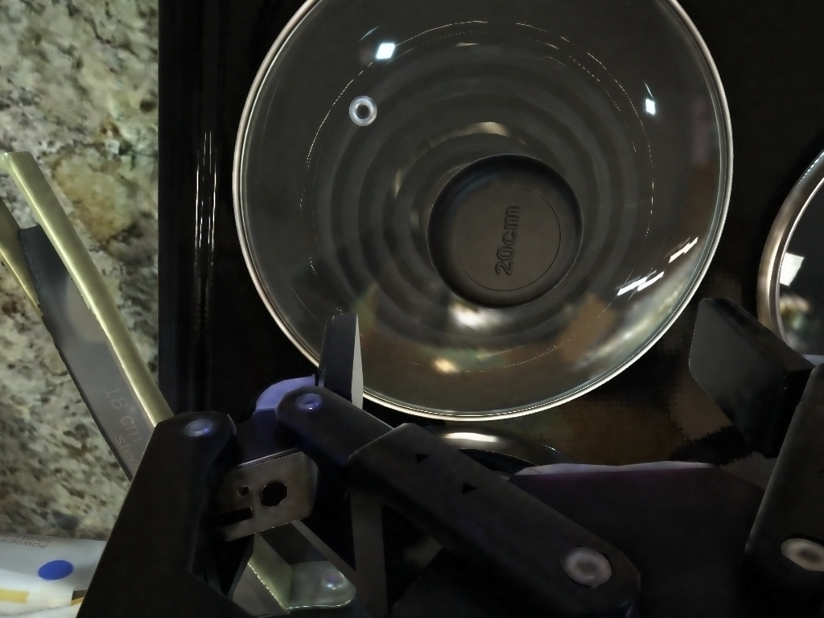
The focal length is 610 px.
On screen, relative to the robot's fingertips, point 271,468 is lower.
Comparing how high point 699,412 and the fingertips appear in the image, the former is lower.
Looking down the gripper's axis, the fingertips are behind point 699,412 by 5.1 inches.
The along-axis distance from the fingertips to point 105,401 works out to 0.6 inches.
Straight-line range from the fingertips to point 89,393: 5.2 inches.
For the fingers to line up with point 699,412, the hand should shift 5.4 inches to the right.
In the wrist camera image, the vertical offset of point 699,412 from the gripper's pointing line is 4.7 inches down.
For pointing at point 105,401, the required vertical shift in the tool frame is down.
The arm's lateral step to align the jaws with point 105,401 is 4.9 inches to the left.
